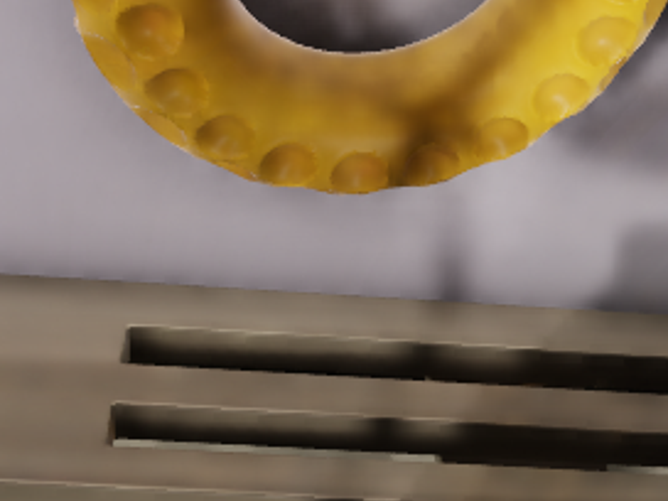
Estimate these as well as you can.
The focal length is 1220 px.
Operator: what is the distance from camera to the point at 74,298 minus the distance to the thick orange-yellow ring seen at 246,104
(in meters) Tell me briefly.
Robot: It's 0.05 m deeper.
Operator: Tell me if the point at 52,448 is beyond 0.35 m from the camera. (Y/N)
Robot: N
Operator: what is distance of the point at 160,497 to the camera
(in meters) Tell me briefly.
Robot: 0.19 m from the camera.
